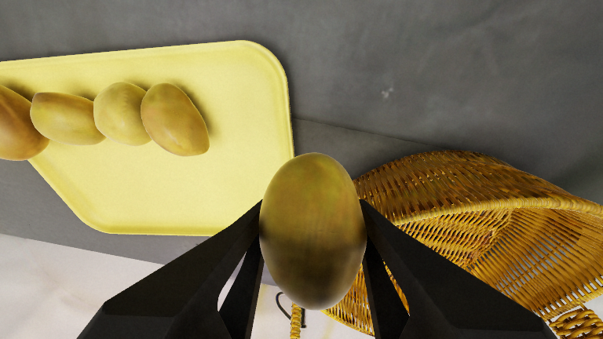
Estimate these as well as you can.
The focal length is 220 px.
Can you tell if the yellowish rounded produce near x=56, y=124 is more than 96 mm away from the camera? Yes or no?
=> Yes
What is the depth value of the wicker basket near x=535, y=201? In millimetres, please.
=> 128 mm
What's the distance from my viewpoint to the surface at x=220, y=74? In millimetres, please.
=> 187 mm
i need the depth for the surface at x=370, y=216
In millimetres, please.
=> 90 mm
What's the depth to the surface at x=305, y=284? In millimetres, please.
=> 75 mm
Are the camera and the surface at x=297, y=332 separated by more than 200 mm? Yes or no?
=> No
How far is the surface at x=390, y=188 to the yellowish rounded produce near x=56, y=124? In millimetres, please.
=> 280 mm
